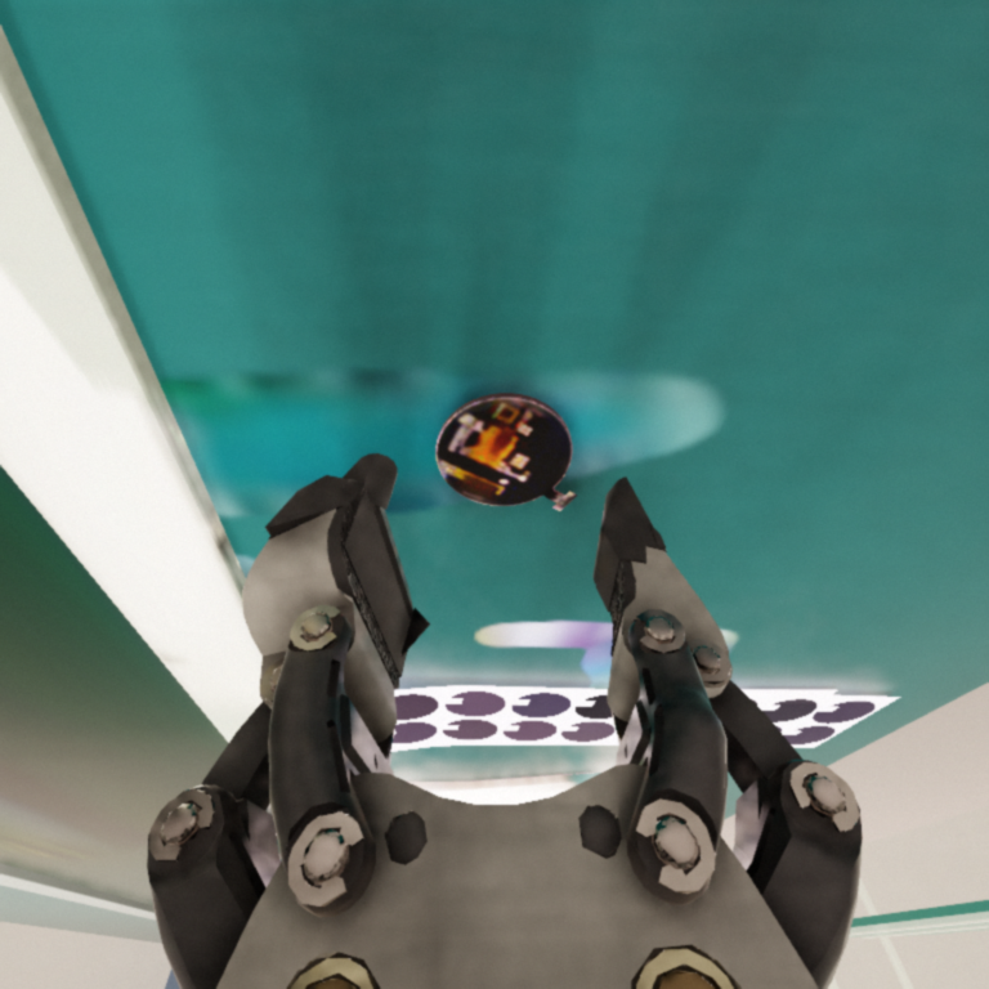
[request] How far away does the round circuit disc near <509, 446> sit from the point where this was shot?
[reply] It's 14.5 centimetres away.
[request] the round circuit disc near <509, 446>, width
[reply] I'd say 4.5 centimetres.
